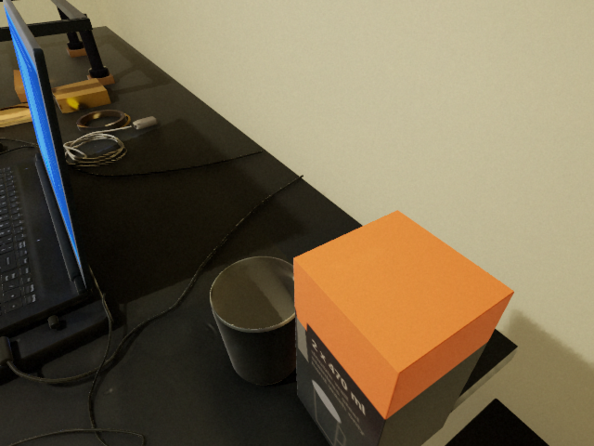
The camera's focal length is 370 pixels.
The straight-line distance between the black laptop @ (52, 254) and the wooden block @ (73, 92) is 0.575 m.
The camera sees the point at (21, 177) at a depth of 0.559 m.
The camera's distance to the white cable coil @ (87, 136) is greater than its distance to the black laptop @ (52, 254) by 0.281 m.
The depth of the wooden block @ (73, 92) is 0.843 m.
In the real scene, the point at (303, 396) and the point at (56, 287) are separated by 0.277 m, point to point.
